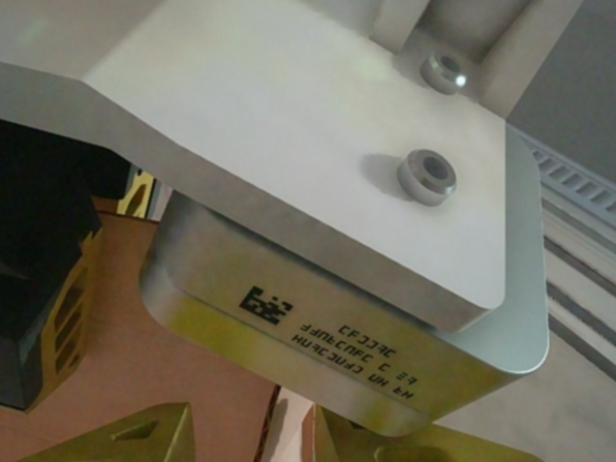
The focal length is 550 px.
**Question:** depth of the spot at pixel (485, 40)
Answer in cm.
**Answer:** about 7.2 centimeters

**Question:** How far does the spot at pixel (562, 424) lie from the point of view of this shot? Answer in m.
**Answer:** about 0.264 meters

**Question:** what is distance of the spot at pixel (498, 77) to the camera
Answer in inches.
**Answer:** about 2.6 inches

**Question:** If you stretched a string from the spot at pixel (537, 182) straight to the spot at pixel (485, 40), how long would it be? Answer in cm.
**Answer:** about 2.0 centimeters

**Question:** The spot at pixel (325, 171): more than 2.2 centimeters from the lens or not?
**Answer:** yep

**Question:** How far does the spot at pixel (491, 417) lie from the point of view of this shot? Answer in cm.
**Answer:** about 26.6 centimeters

